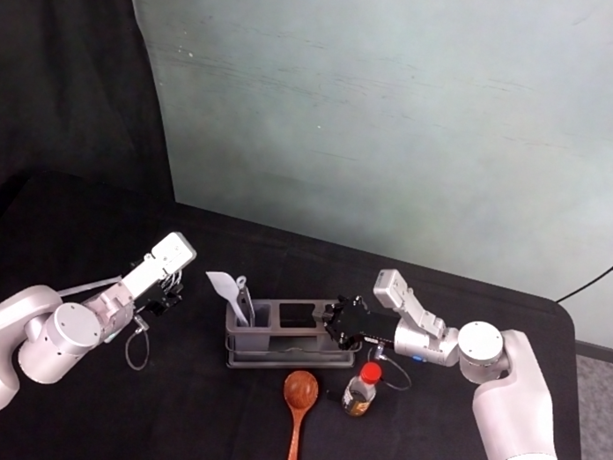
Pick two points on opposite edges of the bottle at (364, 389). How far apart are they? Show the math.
True size ≈ 4.7 cm
Edges: (349, 382), (375, 395)
Apparent size = √((375 − 349)² + (395 − 382)²) = 29 px
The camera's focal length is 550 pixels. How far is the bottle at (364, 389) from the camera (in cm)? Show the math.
Depth = focal length × true size / apparent size = 550 × 4.7 / 29 = 89.1 cm
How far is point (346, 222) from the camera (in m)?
1.62
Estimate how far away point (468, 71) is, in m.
1.11
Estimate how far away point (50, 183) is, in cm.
125.6
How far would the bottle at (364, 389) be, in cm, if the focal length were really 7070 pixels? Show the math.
Depth = focal length × true size / apparent size = 7070 × 4.7 / 29 = 1145.8 cm
